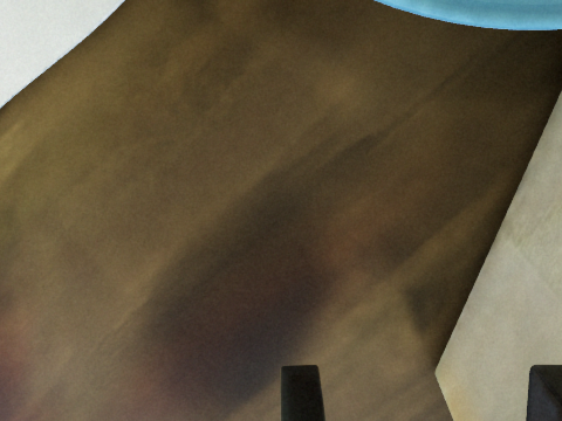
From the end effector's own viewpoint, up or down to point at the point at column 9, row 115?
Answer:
Up
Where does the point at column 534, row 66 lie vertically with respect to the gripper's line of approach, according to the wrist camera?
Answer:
Up: 5.9 cm
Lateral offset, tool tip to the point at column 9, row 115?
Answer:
Left: 9.6 cm
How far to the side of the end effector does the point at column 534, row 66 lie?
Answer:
Right: 4.4 cm
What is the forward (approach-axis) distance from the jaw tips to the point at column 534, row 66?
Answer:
~8.4 cm
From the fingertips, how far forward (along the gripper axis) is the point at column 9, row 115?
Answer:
~7.8 cm
